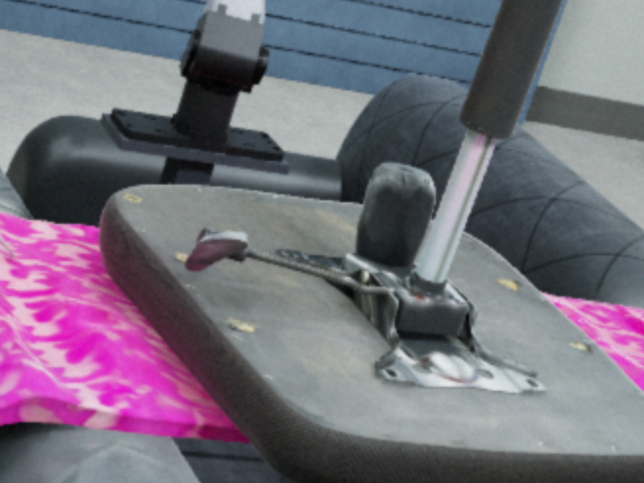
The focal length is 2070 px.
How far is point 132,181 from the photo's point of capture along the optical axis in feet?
9.703

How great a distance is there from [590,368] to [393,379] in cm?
25.4

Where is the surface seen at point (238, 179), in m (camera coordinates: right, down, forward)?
(-0.122, -0.090, 3.024)

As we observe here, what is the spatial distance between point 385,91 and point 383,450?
1.536 m

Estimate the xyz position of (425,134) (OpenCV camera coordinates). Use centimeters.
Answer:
(14.6, -15.2, 294.9)

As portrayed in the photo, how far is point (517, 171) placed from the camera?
9.169ft

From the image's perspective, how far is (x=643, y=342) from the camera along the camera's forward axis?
222.9 centimetres

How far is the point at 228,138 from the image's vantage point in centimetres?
238.1

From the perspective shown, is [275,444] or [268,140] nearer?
[275,444]

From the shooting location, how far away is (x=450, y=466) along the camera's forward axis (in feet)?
5.465

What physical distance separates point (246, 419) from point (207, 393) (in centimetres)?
10.9

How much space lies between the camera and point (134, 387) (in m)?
1.725

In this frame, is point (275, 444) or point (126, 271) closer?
point (275, 444)

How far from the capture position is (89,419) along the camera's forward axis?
1.680 meters

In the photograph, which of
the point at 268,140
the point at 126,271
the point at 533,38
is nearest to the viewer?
the point at 533,38

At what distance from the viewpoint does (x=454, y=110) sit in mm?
2976

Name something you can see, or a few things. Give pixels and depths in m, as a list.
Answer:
- chair tilt mechanism (393, 230): 1.890 m

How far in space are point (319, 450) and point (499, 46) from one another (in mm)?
389
